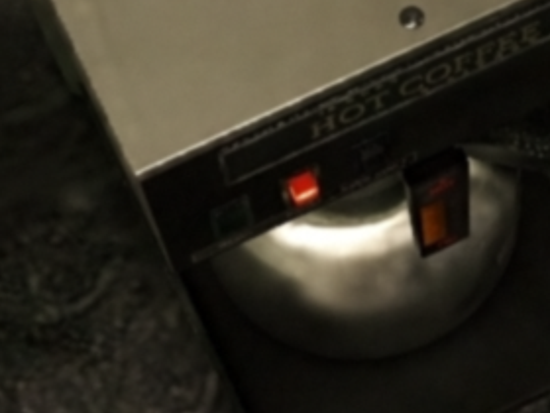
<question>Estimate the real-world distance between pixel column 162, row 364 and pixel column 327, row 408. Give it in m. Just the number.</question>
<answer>0.09</answer>
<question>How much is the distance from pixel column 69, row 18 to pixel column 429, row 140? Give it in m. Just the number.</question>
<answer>0.15</answer>
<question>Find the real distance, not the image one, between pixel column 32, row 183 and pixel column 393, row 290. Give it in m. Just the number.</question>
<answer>0.25</answer>
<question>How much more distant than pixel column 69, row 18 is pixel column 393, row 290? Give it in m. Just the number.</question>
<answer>0.31</answer>
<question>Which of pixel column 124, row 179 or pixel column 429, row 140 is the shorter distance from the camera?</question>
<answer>pixel column 429, row 140</answer>
